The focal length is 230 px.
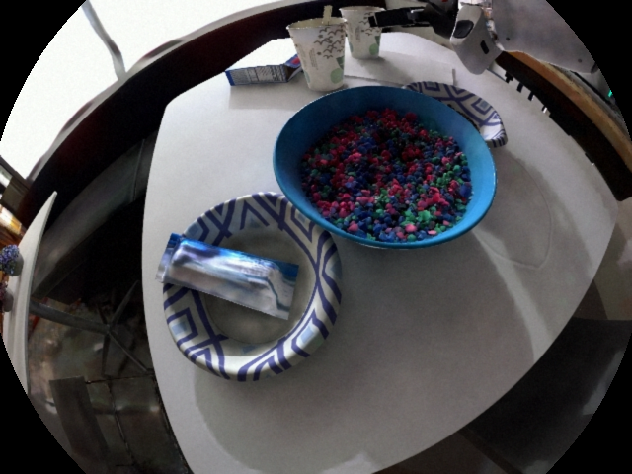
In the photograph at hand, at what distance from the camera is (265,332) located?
167mm

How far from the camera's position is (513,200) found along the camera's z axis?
0.185m

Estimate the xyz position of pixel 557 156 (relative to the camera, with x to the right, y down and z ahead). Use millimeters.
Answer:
(395, -132, 202)

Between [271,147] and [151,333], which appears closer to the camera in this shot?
[151,333]

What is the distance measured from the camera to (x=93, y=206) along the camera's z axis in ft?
2.398

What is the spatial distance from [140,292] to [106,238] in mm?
451

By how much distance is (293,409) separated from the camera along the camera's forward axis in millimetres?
138

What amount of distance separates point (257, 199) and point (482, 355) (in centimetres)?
22.9

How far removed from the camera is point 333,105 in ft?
0.649

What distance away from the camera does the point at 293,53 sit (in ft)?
1.093

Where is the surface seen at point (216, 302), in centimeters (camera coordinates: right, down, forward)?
(-8.8, 5.8, 18.3)

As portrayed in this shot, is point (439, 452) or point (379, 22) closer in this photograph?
point (379, 22)

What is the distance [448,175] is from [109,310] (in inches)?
71.01

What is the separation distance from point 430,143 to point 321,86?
0.710 feet

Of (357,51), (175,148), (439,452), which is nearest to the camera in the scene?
(175,148)

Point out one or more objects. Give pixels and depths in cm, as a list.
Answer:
- blue bowl (296, 134): 18.6 cm
- paper coffee cup (320, 73): 28.1 cm

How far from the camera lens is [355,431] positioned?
0.124m

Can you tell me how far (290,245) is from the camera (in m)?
0.196
